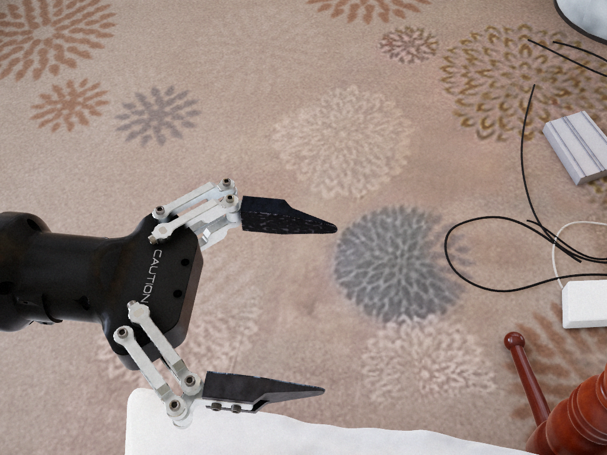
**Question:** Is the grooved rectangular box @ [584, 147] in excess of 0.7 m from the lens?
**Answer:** yes

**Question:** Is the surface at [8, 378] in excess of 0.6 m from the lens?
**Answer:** yes

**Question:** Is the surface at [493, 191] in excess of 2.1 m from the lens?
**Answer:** no

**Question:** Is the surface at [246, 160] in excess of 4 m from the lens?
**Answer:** no

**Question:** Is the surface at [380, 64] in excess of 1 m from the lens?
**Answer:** yes

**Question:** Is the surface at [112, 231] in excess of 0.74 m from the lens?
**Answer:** yes

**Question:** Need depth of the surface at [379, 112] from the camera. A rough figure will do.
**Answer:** As far as I can tell, the surface at [379, 112] is 1.8 m from the camera.

